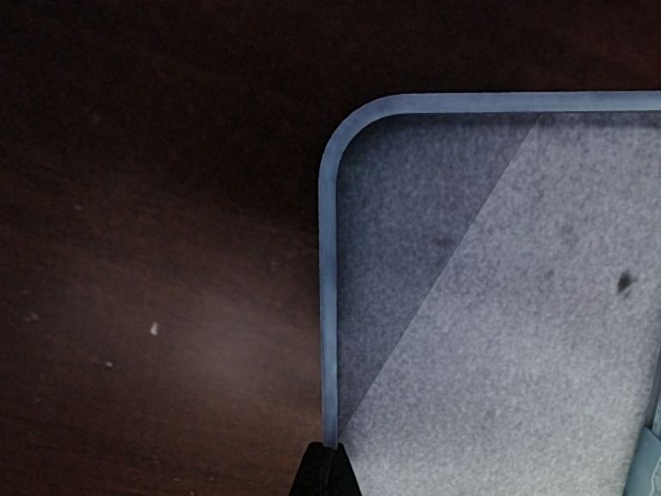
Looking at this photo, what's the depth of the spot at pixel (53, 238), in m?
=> 0.133
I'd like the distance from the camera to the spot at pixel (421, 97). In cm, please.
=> 7.0
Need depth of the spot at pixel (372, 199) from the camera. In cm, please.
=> 8.4
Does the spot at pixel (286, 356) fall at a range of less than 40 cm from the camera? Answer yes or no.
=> Yes.
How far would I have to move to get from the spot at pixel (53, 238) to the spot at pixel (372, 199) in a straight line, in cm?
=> 10.6
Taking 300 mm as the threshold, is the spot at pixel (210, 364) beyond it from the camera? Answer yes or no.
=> No.
